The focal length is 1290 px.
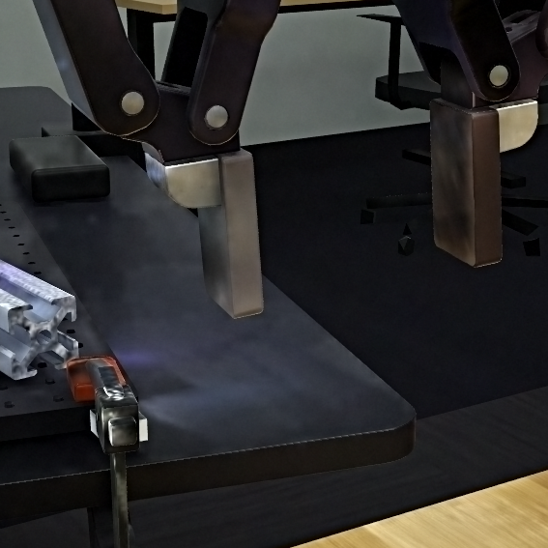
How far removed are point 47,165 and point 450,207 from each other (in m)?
0.863

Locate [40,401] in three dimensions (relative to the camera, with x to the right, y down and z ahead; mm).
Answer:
(-121, 66, 667)

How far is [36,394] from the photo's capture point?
0.676 meters

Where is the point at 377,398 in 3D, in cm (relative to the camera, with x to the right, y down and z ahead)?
(5.7, 6.9, 71.4)

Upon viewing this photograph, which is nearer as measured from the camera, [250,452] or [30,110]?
[250,452]

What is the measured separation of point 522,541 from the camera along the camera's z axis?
0.645 m

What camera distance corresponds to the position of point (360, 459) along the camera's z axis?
0.674 meters

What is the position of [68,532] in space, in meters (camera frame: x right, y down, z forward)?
(-0.351, 0.440, 2.194)

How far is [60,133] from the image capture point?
4.282 ft

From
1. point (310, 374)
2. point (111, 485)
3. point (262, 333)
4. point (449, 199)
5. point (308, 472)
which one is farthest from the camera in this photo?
point (262, 333)

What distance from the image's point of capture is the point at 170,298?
88.0 centimetres

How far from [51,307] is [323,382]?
0.160 metres

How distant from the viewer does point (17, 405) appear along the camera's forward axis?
662 mm

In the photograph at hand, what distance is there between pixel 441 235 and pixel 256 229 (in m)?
0.058

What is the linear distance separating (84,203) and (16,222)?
12.7cm

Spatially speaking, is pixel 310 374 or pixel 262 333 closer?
pixel 310 374

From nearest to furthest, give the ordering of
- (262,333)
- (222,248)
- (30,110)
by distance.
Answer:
(222,248) < (262,333) < (30,110)

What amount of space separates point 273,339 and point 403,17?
0.510 m

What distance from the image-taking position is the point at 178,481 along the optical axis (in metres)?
0.643

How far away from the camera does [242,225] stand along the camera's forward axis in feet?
0.913

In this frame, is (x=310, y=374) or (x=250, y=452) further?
(x=310, y=374)

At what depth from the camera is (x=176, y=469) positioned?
641 millimetres

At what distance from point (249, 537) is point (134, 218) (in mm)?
1198
